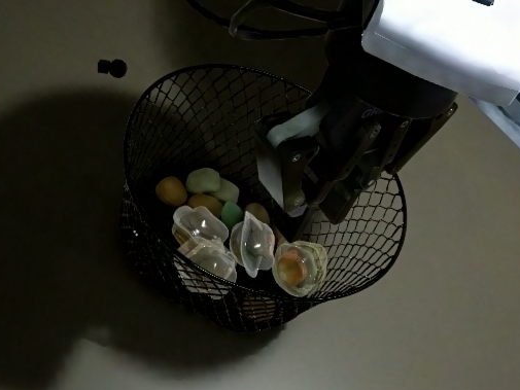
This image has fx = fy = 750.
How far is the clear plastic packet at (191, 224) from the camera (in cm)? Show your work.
Actual size ≈ 3.7 cm
Edge pixels: (173, 226), (223, 223)
Size in the image = √((223 - 173)² + (226 - 223)²) = 50 px
Depth = focal length · actual size / size in the image = 750 · 3.7 / 50 = 55.5 cm
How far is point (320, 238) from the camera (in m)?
0.624
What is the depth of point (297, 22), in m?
0.735
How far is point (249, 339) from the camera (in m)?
0.554
